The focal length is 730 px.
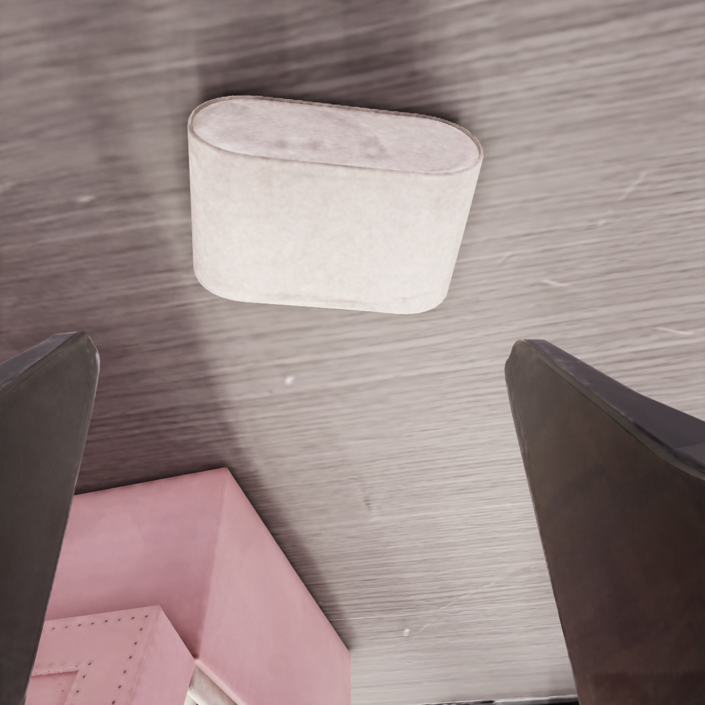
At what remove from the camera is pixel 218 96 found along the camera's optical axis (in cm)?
18.8

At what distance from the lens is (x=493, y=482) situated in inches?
11.75

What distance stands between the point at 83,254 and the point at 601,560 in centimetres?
17.5

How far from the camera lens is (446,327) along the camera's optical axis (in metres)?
0.242

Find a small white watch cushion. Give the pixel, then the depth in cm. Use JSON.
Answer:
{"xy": [401, 229], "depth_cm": 17.7}

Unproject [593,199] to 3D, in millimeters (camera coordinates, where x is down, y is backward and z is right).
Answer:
(-44, -208, 69)

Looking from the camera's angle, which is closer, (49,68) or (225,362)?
(49,68)

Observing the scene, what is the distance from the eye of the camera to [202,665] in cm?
23.6

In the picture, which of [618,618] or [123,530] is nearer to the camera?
[618,618]

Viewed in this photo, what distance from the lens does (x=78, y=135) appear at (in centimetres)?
19.5

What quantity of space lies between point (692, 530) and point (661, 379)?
0.188 metres

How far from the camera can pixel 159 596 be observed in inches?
9.98

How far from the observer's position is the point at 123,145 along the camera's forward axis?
19.7cm

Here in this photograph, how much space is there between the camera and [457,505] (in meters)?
0.309

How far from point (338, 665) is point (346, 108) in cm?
29.1

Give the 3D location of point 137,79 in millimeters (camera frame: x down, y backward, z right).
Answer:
(-69, -185, -54)

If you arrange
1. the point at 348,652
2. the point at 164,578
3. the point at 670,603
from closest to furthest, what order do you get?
the point at 670,603 < the point at 164,578 < the point at 348,652

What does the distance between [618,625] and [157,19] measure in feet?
0.534
